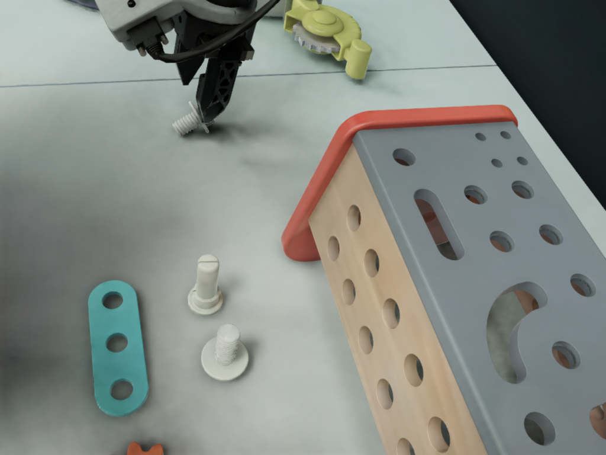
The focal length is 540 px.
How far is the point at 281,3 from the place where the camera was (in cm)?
65.7

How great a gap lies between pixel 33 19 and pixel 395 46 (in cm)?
42.4

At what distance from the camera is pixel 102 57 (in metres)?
0.577

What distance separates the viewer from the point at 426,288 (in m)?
0.284

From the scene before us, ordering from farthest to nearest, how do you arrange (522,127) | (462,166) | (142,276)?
(522,127)
(142,276)
(462,166)

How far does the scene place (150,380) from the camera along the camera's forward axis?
0.384 meters

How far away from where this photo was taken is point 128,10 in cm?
38.8

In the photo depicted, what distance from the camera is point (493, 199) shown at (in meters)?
0.331

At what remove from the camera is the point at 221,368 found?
0.384 meters

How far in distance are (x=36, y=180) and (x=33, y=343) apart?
15.3 cm

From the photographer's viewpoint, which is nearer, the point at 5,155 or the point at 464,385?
the point at 464,385

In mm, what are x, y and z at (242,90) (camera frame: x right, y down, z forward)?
(-65, -148, 587)

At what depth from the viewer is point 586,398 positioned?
26.1 centimetres

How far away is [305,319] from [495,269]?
180mm

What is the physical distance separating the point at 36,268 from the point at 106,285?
0.189 feet

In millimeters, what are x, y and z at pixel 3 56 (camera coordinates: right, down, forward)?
(-305, -174, 551)

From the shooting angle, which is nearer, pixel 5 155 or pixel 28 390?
pixel 28 390
